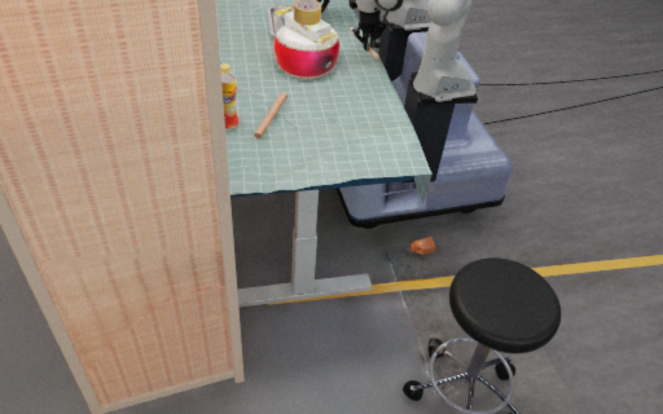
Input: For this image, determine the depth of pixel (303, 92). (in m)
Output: about 2.08 meters
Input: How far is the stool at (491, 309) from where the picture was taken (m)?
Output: about 1.67 meters
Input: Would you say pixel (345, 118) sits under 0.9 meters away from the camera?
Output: no
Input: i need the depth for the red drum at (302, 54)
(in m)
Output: about 2.07 meters
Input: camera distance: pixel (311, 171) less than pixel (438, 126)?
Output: yes
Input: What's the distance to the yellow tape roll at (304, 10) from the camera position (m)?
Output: about 2.03 meters
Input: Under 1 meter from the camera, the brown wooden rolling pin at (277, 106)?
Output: no
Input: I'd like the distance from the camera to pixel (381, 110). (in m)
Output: about 2.03 meters
